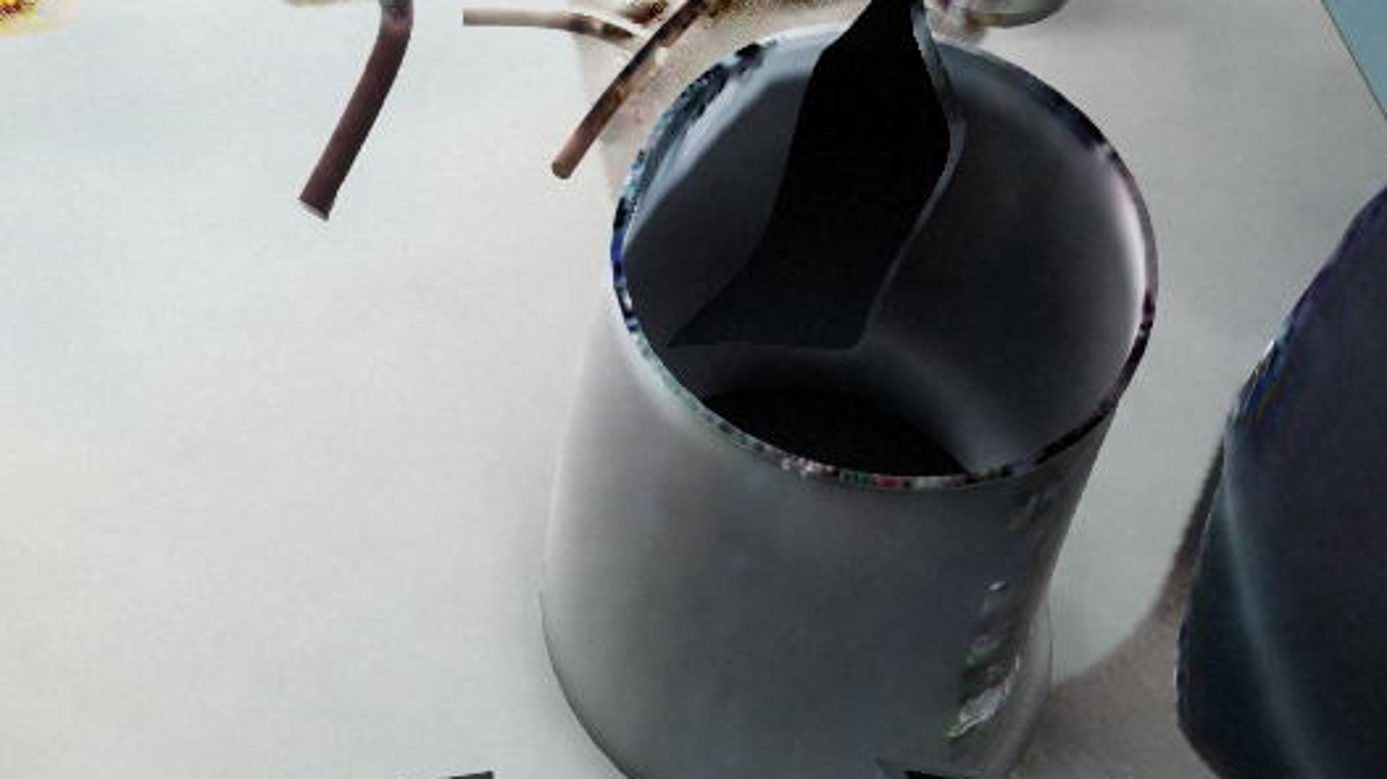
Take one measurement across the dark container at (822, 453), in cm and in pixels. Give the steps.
Physical size ≈ 6.2 cm
Edges: (602, 281), (1110, 424)
Apparent size = sqrt((1110 - 602)^2 + (424 - 281)^2) = 528 px
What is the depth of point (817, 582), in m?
0.221
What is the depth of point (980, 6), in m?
0.370
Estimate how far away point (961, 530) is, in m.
0.211
